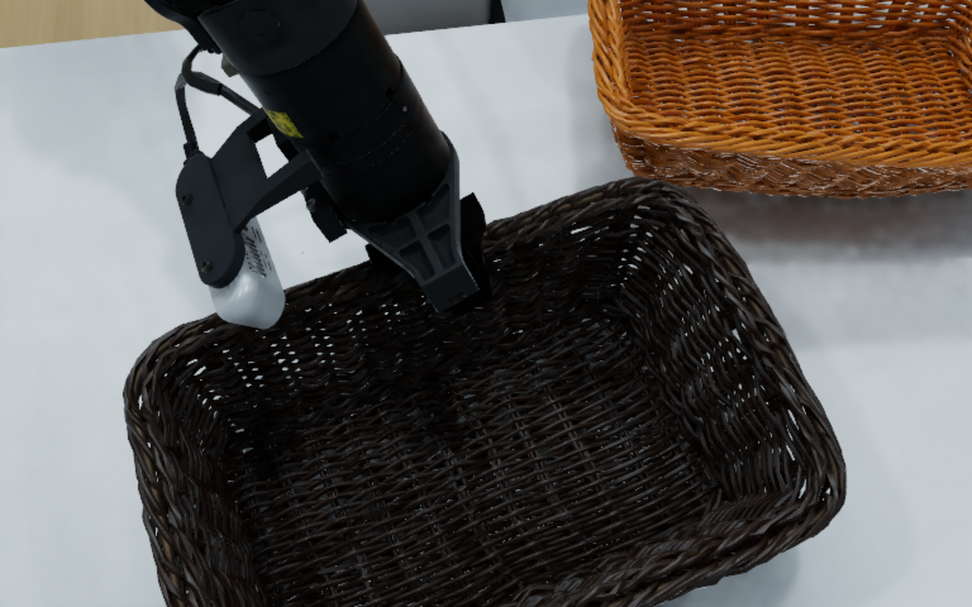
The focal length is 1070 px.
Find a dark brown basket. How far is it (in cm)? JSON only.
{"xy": [582, 574], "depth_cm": 53.0}
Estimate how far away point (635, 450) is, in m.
0.562
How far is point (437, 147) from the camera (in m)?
0.460
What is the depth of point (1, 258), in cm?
63.7
